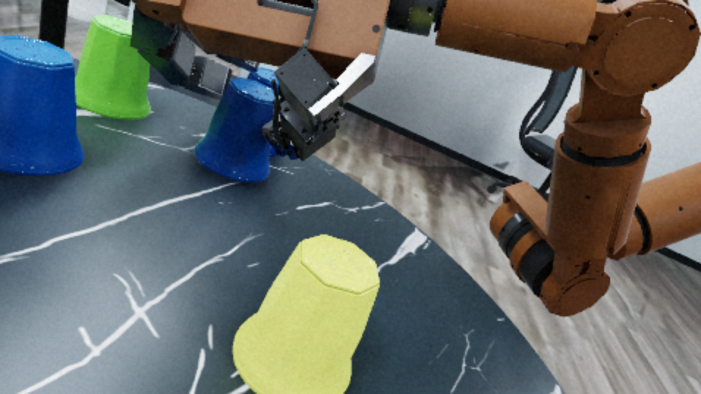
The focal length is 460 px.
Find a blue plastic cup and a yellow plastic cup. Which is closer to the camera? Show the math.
Blue plastic cup: at (238, 158), depth ~ 42.2 cm
Yellow plastic cup: at (330, 317), depth ~ 23.3 cm
Comparison: 23.3 < 42.2
Answer: yellow plastic cup
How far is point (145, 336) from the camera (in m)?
0.252
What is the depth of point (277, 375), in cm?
24.6
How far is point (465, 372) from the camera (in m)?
0.336
